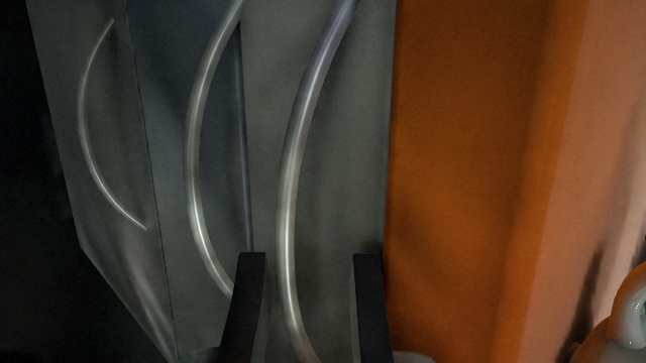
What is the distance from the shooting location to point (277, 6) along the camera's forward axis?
0.124 meters

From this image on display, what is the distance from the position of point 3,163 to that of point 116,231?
0.819 feet

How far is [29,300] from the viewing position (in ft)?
1.706

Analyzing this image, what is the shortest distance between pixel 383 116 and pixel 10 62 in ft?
1.751

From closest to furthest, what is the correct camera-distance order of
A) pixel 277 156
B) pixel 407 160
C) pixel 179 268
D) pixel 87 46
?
pixel 407 160
pixel 277 156
pixel 179 268
pixel 87 46

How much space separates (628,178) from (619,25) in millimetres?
98

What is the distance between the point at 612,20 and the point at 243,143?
0.405ft

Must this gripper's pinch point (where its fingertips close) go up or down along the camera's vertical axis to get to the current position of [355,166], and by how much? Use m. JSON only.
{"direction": "up", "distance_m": 0.031}

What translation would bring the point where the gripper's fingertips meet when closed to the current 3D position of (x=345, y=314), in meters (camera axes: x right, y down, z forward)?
(0.012, 0.020, 0.020)

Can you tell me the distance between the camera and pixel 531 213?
2.96 inches

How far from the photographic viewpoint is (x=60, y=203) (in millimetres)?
519

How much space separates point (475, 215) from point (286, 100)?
7.5cm

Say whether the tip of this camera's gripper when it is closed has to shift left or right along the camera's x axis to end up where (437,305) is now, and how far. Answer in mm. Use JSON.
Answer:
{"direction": "right", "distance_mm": 33}

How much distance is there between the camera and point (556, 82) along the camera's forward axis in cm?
6.7

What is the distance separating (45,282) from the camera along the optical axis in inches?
20.81

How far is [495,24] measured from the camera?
0.071m

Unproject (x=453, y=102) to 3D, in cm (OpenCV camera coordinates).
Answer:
(2.8, -1.7, 8.0)

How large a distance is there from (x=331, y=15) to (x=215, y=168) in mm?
104

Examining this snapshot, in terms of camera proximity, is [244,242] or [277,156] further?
[244,242]

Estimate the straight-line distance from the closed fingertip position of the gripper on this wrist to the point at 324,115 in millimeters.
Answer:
47

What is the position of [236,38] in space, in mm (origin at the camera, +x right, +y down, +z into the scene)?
(-33, -55, 146)

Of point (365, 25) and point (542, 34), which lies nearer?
point (542, 34)

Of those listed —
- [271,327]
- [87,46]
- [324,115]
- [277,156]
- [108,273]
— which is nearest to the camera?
[324,115]

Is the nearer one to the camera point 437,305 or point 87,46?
point 437,305

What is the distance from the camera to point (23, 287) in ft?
1.678

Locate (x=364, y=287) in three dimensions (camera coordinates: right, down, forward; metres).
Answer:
(0.011, 0.027, 0.097)

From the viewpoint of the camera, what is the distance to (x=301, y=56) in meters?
0.121
